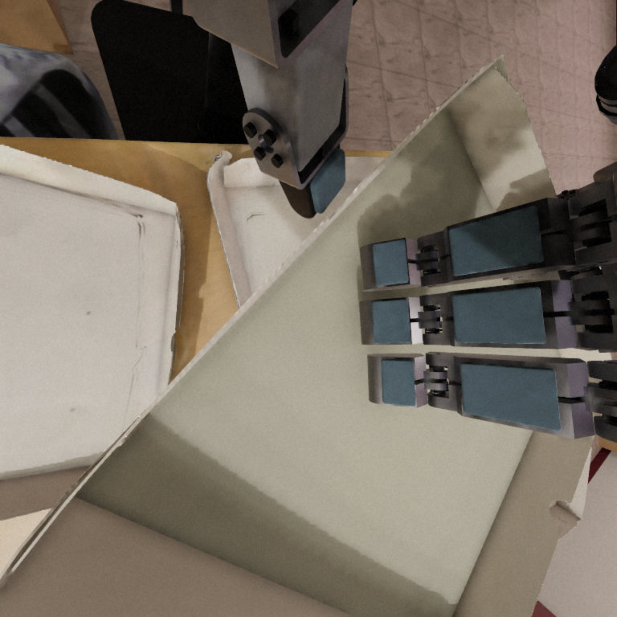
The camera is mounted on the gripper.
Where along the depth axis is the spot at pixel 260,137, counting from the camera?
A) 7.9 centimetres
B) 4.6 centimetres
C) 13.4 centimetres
A
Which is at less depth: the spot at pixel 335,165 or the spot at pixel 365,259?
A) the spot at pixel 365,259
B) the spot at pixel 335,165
B
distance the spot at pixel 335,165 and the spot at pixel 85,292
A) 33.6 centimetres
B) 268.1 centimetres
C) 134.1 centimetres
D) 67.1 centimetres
A
